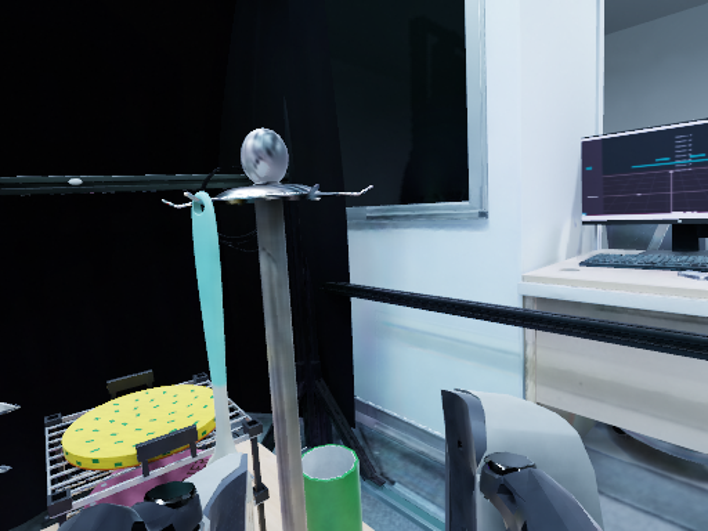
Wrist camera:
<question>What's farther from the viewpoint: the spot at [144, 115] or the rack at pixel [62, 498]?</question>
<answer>spot at [144, 115]</answer>
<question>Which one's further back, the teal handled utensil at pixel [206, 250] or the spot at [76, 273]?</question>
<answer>spot at [76, 273]</answer>
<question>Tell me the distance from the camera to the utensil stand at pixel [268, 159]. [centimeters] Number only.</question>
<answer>25.6</answer>
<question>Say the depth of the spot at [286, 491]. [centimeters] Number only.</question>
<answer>29.2</answer>
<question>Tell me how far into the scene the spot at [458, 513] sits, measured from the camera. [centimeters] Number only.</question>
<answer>9.1</answer>
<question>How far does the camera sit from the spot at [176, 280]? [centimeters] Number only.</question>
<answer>154.5</answer>
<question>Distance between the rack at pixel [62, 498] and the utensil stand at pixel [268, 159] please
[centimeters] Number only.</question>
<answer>32.3</answer>
